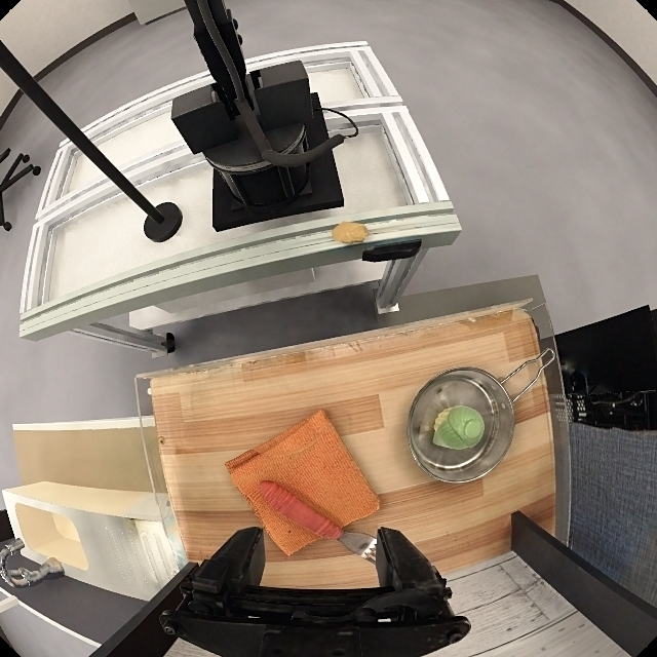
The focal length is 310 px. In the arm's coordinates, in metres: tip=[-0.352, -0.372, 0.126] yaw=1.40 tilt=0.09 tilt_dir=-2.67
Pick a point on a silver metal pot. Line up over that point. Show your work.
Silver metal pot: at (450, 468)
Spot straight below the gripper: (330, 478)
Offset right in the picture ≈ 0.105 m
Offset up in the picture ≈ 0.002 m
Picture right, in the arm's axes = (cos(yaw), sin(yaw)) = (cos(1.40), sin(1.40)) = (0.170, 0.985)
Picture up, in the arm's axes = (-sin(yaw), cos(yaw)) = (-0.985, 0.170)
Move = offset right × picture right + offset up × picture up = 0.105 × (0.170, 0.985) + 0.002 × (-0.985, 0.170) = (0.016, 0.104) m
Goal = tip + move = (-0.352, -0.372) + (0.016, 0.104) = (-0.336, -0.268) m
Distance to move = √(0.016² + 0.104²) = 0.105 m
Already lined up (within 0.02 m)? 0.105 ≥ 0.02, so no
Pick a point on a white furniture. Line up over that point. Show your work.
White furniture: at (111, 424)
Spot straight below the gripper: (330, 478)
Offset right in the picture ≈ -0.307 m
Offset up in the picture ≈ 0.013 m
Picture right, in the arm's axes = (cos(yaw), sin(yaw)) = (cos(1.40), sin(1.40)) = (0.170, 0.985)
Picture up, in the arm's axes = (-sin(yaw), cos(yaw)) = (-0.985, 0.170)
Move = offset right × picture right + offset up × picture up = -0.307 × (0.170, 0.985) + 0.013 × (-0.985, 0.170) = (-0.065, -0.300) m
Goal = tip + move = (-0.352, -0.372) + (-0.065, -0.300) = (-0.417, -0.672) m
Distance to move = √((-0.065)² + (-0.300)²) = 0.307 m
Already lined up (within 0.02 m)? 0.307 ≥ 0.02, so no
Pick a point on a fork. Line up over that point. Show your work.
Fork: at (312, 516)
Spot straight below the gripper: (330, 478)
Offset right in the picture ≈ -0.015 m
Offset up in the picture ≈ -0.032 m
Picture right, in the arm's axes = (cos(yaw), sin(yaw)) = (cos(1.40), sin(1.40)) = (0.170, 0.985)
Picture up, in the arm's axes = (-sin(yaw), cos(yaw)) = (-0.985, 0.170)
Move = offset right × picture right + offset up × picture up = -0.015 × (0.170, 0.985) + (-0.032) × (-0.985, 0.170) = (0.029, -0.020) m
Goal = tip + move = (-0.352, -0.372) + (0.029, -0.020) = (-0.323, -0.392) m
Distance to move = √(0.029² + (-0.020)²) = 0.035 m
Already lined up (within 0.02 m)? 0.035 ≥ 0.02, so no
